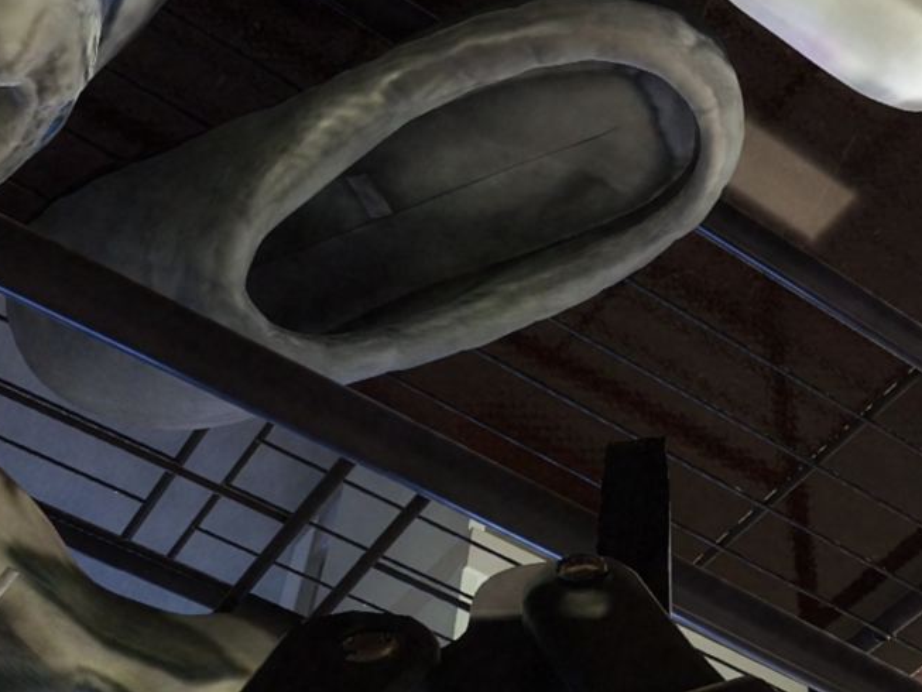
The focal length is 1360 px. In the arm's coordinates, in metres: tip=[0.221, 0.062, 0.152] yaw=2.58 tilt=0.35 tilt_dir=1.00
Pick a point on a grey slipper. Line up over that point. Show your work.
Grey slipper: pixel (422, 228)
Spot straight below the gripper: (797, 9)
Offset right in the picture ≈ -0.104 m
Offset up in the picture ≈ -0.120 m
Picture right, in the arm's axes = (cos(yaw), sin(yaw)) = (cos(2.58), sin(2.58)) = (-0.846, 0.533)
Picture up, in the arm's axes = (-sin(yaw), cos(yaw)) = (-0.533, -0.846)
Move = offset right · picture right + offset up · picture up = -0.104 · (-0.846, 0.533) + (-0.120) · (-0.533, -0.846) = (0.152, 0.046) m
Goal = tip + move = (0.221, 0.062) + (0.152, 0.046) = (0.373, 0.108) m
Distance to move = √(0.152² + 0.046²) = 0.159 m
Lined up already (within 0.02 m)? 0.159 ≥ 0.02, so no
